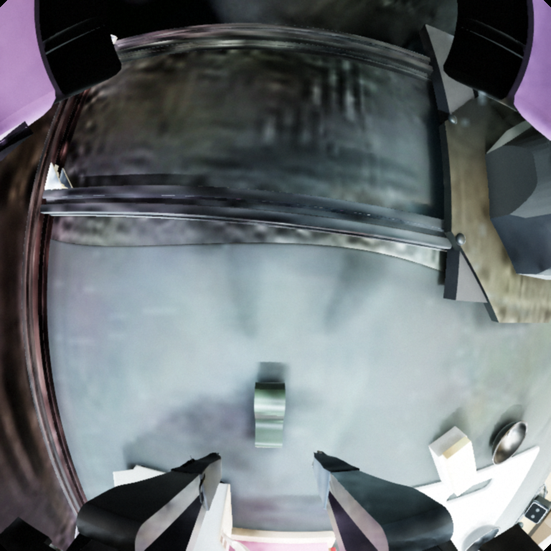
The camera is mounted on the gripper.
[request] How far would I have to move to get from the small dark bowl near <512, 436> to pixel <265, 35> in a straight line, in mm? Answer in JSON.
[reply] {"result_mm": 483}
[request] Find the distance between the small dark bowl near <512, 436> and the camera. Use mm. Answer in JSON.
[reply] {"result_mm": 178}
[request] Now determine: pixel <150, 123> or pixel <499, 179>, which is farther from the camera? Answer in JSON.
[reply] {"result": "pixel <150, 123>"}
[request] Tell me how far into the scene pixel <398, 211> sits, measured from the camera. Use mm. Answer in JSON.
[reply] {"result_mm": 160}
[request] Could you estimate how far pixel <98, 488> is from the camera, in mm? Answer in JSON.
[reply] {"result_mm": 183}
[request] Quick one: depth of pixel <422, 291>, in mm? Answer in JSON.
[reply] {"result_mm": 180}
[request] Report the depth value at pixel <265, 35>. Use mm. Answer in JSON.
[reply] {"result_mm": 158}
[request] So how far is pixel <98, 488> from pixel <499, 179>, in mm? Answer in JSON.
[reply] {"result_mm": 479}
